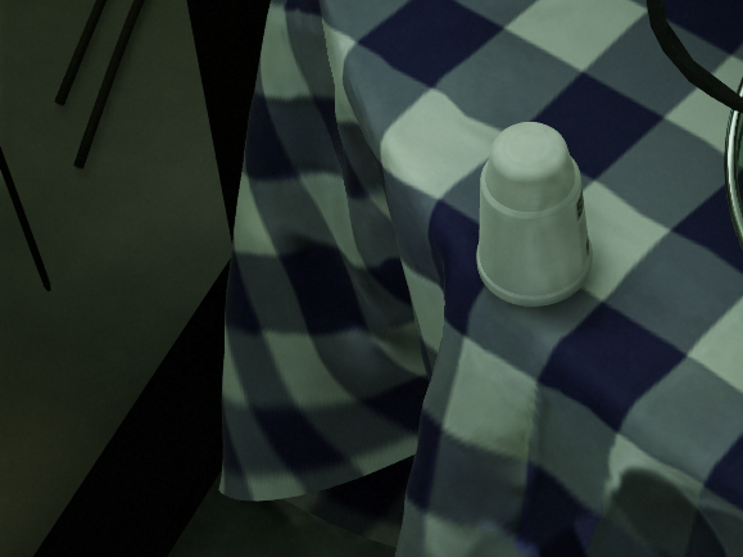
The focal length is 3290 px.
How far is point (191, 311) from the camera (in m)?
2.206
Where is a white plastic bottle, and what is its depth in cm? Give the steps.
Pixel: (544, 205)
Endpoints: (479, 214), (584, 214)
Span in pixels = 584 - 479 = 105 px
Physical span ≈ 4.0 cm
Distance = focal length × physical span / span in pixels = 3290 × 4.0 / 105 = 125.3 cm
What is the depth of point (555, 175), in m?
1.220
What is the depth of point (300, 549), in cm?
208.6
